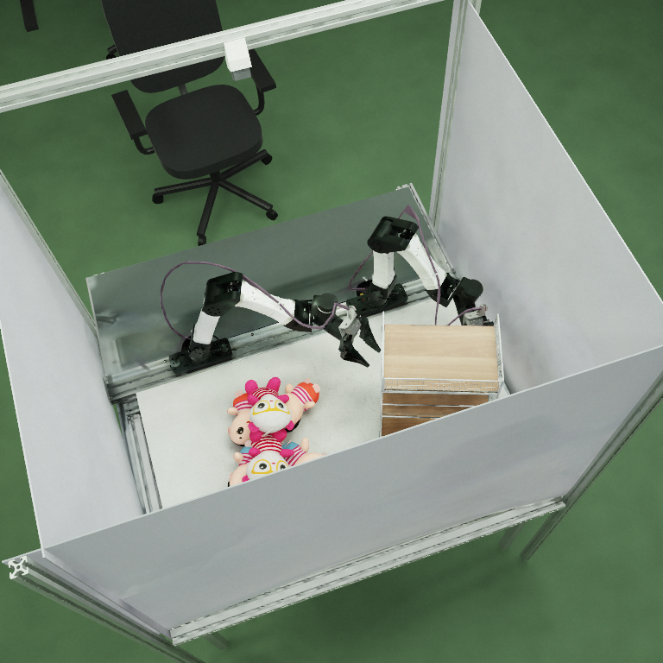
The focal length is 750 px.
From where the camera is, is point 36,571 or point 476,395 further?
point 476,395

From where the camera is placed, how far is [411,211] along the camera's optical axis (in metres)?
2.196

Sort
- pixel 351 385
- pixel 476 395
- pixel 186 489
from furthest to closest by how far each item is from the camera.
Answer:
1. pixel 351 385
2. pixel 186 489
3. pixel 476 395

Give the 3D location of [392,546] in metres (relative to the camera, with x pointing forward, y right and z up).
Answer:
(2.155, 0.176, -0.619)

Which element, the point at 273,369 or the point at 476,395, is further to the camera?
the point at 273,369

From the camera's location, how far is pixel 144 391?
7.906 feet

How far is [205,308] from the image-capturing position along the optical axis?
2.093 meters

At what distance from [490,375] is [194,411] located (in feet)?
3.156

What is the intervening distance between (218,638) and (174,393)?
877mm

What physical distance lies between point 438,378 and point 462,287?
359 millimetres

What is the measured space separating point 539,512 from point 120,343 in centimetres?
143.9

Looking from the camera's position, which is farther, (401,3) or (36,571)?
(401,3)

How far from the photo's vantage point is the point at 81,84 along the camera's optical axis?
1724 millimetres

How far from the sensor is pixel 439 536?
216.4 cm

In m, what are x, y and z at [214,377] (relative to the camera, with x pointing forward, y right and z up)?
(2.425, -0.380, -0.150)

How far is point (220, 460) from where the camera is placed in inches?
90.00

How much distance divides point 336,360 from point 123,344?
717 millimetres

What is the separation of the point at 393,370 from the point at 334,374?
0.490 meters

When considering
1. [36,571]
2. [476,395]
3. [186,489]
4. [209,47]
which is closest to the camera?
[36,571]

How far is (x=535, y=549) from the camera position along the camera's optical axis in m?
2.706

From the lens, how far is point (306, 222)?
271.9cm

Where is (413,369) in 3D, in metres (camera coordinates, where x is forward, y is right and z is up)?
(1.952, 0.215, -0.098)

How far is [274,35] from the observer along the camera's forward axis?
1782 millimetres
